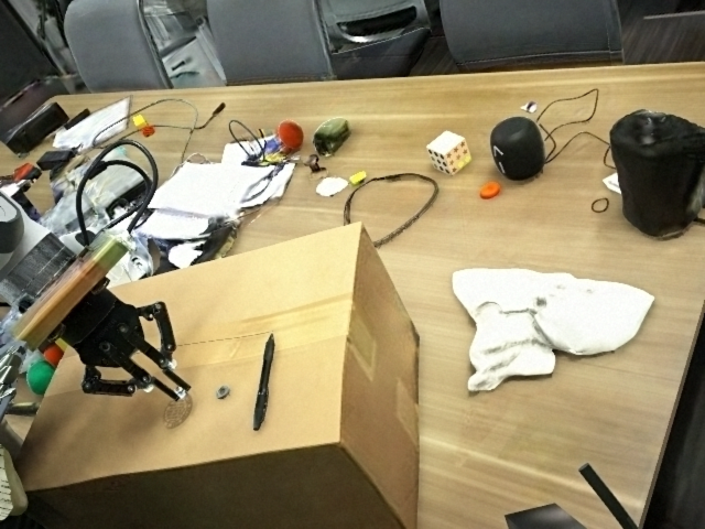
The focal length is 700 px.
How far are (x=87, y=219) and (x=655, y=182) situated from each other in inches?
44.47

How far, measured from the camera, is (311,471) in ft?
2.559

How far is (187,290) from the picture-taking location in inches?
40.34

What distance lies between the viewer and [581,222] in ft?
3.901

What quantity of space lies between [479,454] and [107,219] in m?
1.065

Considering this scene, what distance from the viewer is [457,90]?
5.343ft

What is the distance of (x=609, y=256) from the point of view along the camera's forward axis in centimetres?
111.4

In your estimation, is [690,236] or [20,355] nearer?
[20,355]

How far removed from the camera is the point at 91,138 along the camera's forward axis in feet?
7.414

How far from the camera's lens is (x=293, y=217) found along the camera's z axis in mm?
1522

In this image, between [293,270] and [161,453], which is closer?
[161,453]

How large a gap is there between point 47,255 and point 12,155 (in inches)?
76.23

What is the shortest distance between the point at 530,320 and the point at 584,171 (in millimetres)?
363

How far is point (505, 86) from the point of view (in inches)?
61.67

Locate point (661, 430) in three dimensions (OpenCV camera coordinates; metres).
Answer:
(0.391, 0.210, 0.885)

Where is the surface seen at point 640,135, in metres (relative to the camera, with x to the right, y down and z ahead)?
(0.432, -0.194, 1.049)

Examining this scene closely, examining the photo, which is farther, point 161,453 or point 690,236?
point 690,236
